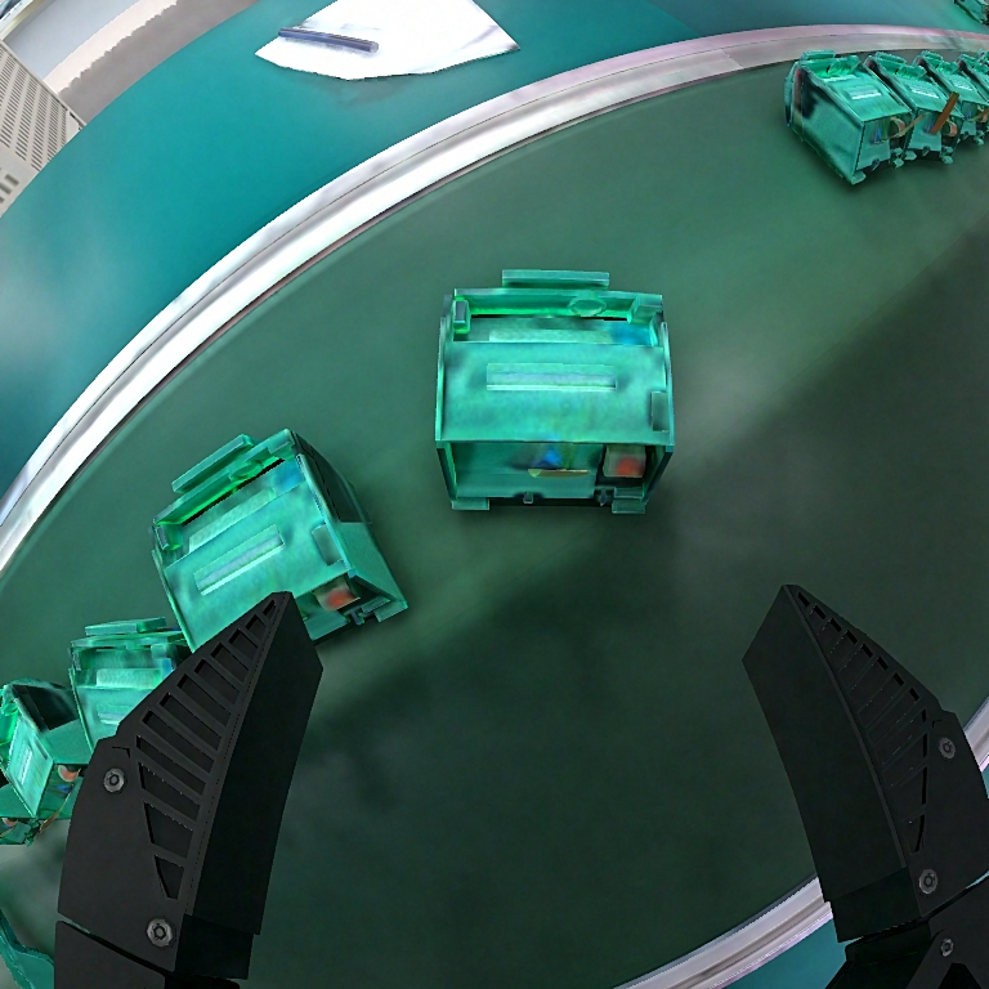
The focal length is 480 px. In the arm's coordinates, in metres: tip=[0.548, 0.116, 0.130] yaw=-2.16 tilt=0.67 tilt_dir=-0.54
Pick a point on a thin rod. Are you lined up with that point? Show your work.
Thin rod: pixel (316, 36)
Where the gripper would land if lowered vertically: (528, 548)
Gap right in the picture ≈ -0.129 m
Gap up in the picture ≈ 0.321 m
Picture right, in the arm's axes = (cos(yaw), sin(yaw)) = (cos(-2.16), sin(-2.16)) = (-0.556, -0.831)
Picture up, in the arm's axes = (-sin(yaw), cos(yaw)) = (0.831, -0.556)
Move = gap right · picture right + gap up · picture up = -0.129 · (-0.556, -0.831) + 0.321 · (0.831, -0.556) = (0.338, -0.071) m
Goal = tip + move = (0.548, 0.116) + (0.338, -0.071) = (0.886, 0.045) m
Distance to move = √(0.338² + (-0.071)²) = 0.345 m
Lined up (within 0.02 m)? 0.345 ≥ 0.02, so no
